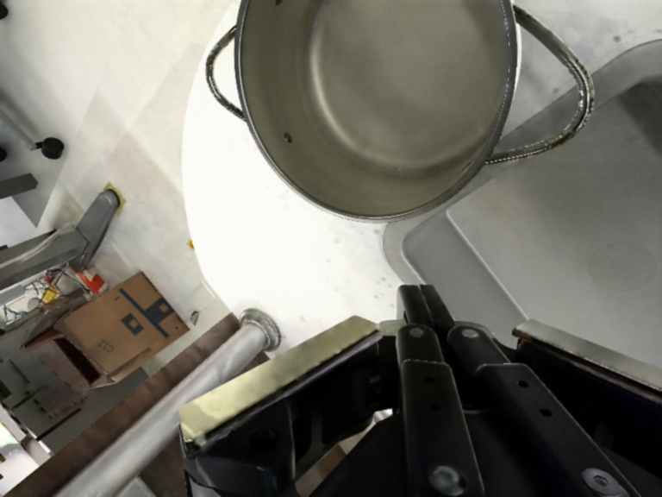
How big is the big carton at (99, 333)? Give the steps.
Real size ≈ 46.6 cm
Edge pixels: (50, 369), (158, 291)
Size in pixels = √((158 - 50)² + (369 - 291)²) = 133 px
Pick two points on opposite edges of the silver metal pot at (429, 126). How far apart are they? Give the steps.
Real size ≈ 16.7 cm
Edge pixels: (230, 111), (592, 111)
Size in pixels = 592 - 230 = 362 px
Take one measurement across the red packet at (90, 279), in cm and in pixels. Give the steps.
Real size ≈ 11.3 cm
Edge pixels: (82, 269), (101, 292)
Size in pixels = √((101 - 82)² + (292 - 269)²) = 30 px
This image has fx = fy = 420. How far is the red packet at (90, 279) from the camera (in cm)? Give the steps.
Depth = focal length × real size / size in pixels = 420 × 11.3 / 30 = 158.2 cm
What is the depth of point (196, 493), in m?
0.08
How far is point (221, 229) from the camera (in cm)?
35.2
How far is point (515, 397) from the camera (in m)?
0.09
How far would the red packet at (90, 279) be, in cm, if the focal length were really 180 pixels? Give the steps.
Depth = focal length × real size / size in pixels = 180 × 11.3 / 30 = 67.8 cm
